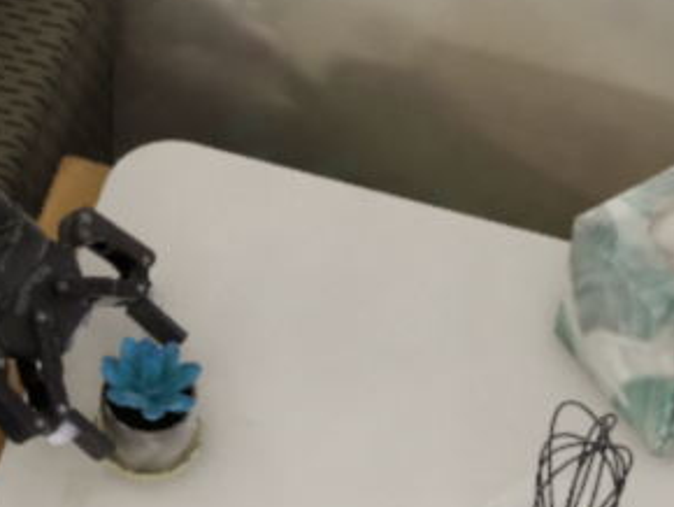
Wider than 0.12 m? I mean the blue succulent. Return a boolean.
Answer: false
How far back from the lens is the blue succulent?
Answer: It's roughly 2.34 m from the lens.
